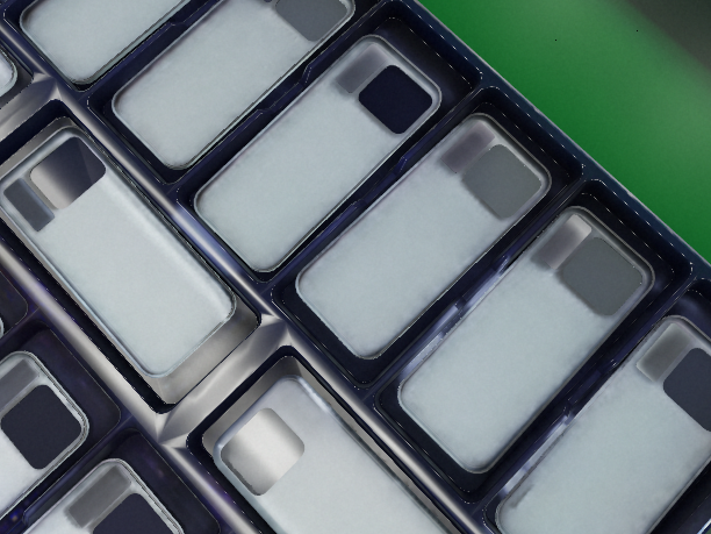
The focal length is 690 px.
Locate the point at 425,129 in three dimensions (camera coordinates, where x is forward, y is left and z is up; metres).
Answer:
(0.347, -0.036, 0.069)

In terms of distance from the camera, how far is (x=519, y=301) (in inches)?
12.93

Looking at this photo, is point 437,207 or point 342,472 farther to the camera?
point 437,207

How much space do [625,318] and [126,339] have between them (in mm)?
236

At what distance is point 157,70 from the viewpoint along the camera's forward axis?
14.03 inches

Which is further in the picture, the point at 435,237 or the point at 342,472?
the point at 435,237

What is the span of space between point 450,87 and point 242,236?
0.130 metres

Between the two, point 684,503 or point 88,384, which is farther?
point 88,384

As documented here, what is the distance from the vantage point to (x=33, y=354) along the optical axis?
33.0cm

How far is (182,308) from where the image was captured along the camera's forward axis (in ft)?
1.094

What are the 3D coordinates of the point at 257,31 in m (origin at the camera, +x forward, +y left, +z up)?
(0.359, 0.051, 0.122)

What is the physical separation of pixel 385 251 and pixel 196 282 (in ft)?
0.301

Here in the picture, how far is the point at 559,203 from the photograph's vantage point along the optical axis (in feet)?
1.066

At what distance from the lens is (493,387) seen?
1.054ft

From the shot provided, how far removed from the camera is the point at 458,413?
0.320m

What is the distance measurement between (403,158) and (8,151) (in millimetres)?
197

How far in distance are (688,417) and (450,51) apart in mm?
208

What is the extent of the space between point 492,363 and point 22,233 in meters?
0.233

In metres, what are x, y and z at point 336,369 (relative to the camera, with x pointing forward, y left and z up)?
(0.314, 0.009, -0.046)

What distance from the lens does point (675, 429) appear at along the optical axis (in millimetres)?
315

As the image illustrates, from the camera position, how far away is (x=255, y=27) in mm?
359
